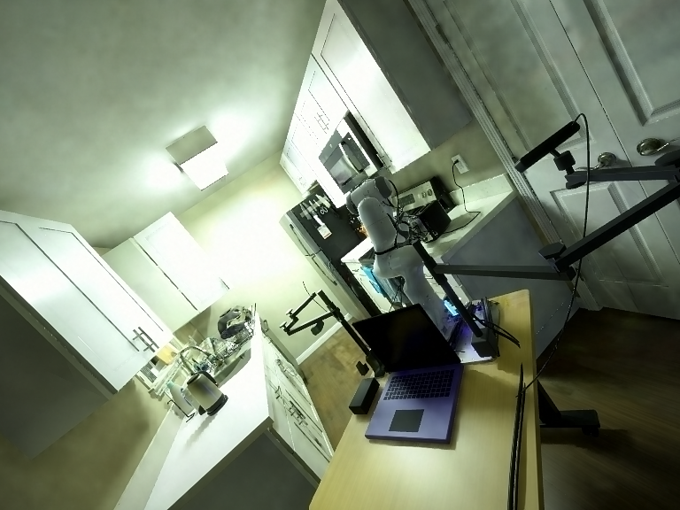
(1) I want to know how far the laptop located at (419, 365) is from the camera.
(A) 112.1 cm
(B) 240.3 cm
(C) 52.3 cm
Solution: (A) 112.1 cm
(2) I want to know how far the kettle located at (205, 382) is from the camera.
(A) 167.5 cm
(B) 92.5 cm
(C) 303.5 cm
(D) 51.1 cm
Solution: (A) 167.5 cm
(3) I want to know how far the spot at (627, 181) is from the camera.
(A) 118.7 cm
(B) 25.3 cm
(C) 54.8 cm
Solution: (A) 118.7 cm
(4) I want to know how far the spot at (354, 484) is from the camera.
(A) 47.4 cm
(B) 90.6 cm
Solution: (B) 90.6 cm
